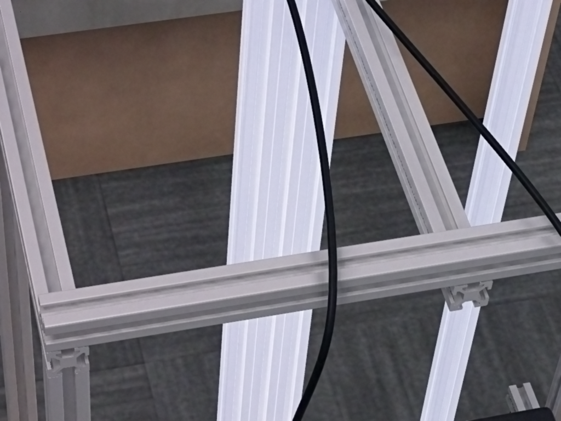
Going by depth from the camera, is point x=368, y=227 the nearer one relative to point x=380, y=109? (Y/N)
N
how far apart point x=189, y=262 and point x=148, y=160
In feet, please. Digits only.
0.4
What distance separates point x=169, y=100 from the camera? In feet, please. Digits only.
5.9
